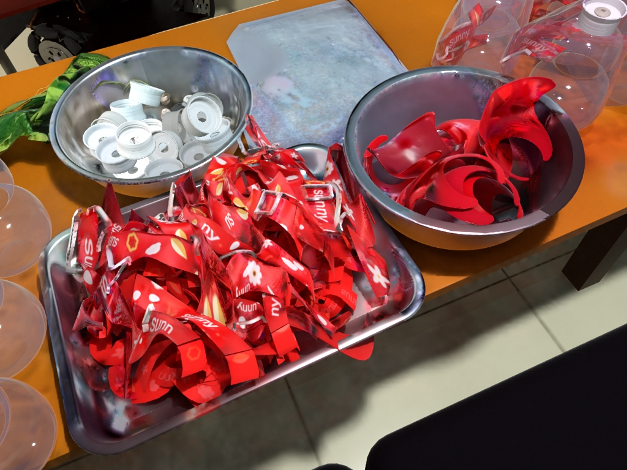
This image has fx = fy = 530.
- Say the depth of the red strap at column 131, row 242.
- 20.2 inches
- Is it the case that the surface at column 114, row 259 lies farther from the camera than the surface at column 381, row 212? Reply YES or NO.
- NO
- distance from camera to the surface at column 553, row 213?
- 20.5 inches
- Looking at this photo, is the surface at column 142, row 76 or the surface at column 19, row 14 farther from where the picture was taken?
- the surface at column 19, row 14
